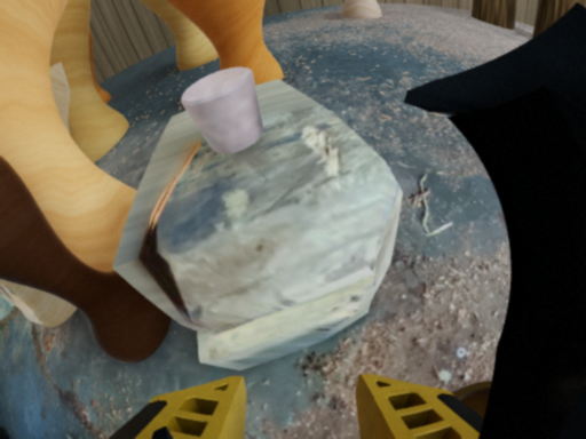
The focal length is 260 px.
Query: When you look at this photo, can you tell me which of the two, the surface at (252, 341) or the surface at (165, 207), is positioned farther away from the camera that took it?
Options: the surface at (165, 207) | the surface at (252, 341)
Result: the surface at (252, 341)
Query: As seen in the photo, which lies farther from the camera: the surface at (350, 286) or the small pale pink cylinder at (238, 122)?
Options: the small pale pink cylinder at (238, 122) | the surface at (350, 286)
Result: the surface at (350, 286)
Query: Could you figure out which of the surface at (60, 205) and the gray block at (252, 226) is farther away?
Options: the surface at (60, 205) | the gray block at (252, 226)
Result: the surface at (60, 205)
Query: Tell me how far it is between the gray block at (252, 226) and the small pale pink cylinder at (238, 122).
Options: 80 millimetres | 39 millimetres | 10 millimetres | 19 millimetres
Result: 80 millimetres
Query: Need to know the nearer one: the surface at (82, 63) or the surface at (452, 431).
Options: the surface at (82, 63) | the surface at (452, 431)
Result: the surface at (452, 431)
